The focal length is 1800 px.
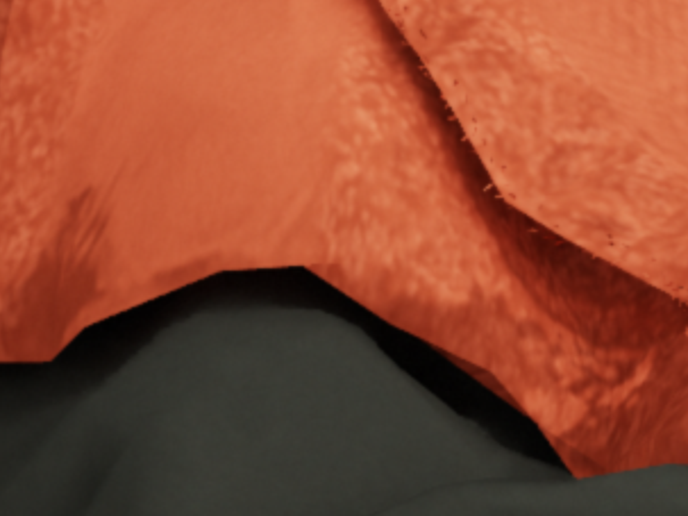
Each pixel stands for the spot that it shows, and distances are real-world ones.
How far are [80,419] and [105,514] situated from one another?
23mm

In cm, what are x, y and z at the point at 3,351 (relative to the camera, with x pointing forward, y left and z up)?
(29.7, 5.5, -1.5)

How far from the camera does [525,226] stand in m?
0.280

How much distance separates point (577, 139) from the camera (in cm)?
27.0

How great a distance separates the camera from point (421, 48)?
278 mm

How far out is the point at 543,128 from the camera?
0.271 meters

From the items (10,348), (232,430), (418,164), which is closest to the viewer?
(232,430)

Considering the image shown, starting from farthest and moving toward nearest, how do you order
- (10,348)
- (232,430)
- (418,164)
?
(10,348) → (418,164) → (232,430)

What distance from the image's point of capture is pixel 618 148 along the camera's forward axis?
0.268 meters

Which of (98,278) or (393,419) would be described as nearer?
(393,419)

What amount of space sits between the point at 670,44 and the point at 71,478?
0.378 feet

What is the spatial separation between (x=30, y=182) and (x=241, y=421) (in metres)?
0.075

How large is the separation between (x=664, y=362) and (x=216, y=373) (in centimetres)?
6.3

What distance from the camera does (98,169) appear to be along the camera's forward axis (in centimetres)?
29.6

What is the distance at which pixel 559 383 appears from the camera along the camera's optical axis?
0.868 ft

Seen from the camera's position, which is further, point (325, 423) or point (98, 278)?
point (98, 278)

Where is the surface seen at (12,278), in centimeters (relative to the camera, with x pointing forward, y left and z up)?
(29.9, 5.4, -0.3)

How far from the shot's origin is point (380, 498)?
0.238 m

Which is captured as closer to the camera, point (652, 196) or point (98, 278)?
point (652, 196)

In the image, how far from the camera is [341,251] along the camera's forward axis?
10.53 inches

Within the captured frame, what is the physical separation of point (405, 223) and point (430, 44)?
0.030 metres

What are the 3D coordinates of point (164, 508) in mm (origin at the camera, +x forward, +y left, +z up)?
(235, 23, -32)

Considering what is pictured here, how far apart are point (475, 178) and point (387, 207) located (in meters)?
0.017
